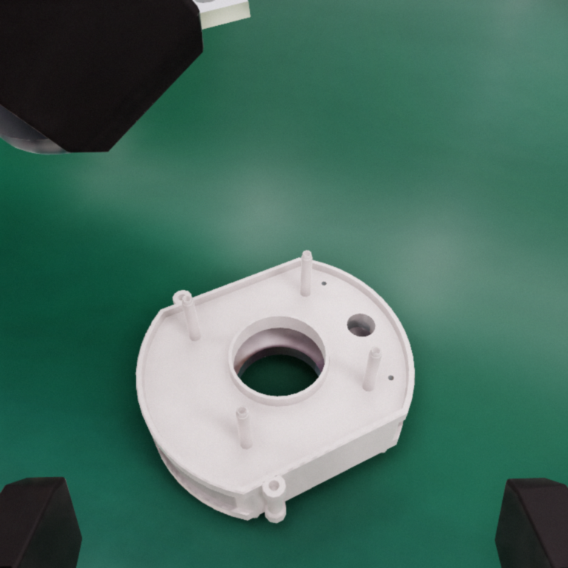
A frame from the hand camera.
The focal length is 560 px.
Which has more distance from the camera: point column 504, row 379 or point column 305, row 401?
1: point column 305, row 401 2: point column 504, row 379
2: point column 504, row 379

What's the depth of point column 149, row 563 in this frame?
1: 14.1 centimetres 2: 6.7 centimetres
1: 14.1 centimetres

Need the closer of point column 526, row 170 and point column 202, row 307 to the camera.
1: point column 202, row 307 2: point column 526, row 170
1: point column 202, row 307

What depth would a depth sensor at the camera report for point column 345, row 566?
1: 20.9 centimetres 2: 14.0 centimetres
2: 14.0 centimetres

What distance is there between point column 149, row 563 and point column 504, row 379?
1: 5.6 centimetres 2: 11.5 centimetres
2: 11.5 centimetres

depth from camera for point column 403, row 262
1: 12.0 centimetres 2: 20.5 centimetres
2: 20.5 centimetres

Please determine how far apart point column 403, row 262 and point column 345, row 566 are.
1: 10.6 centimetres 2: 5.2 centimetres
1: 10.6 centimetres

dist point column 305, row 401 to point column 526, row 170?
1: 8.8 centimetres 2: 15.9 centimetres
2: 15.9 centimetres

